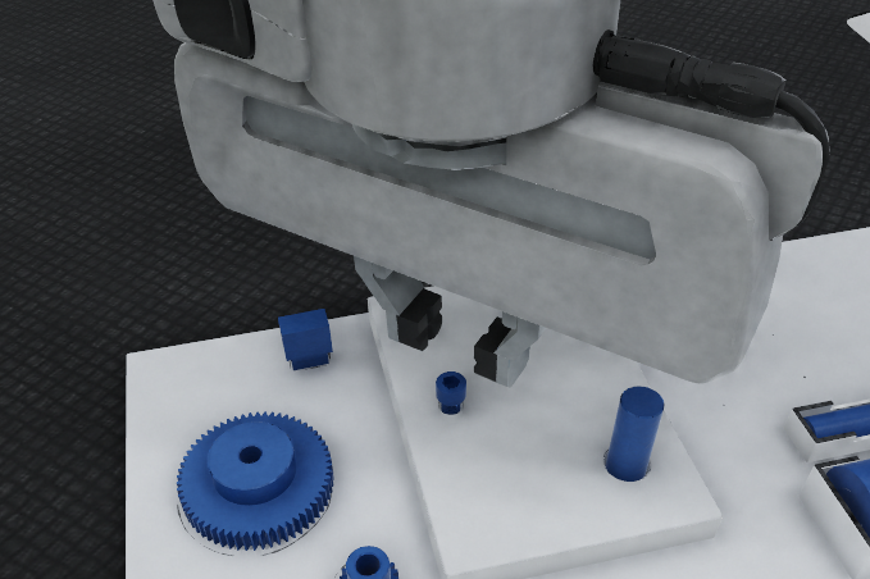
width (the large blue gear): 6.0 centimeters
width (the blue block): 2.1 centimeters
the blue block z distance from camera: 37.7 centimeters
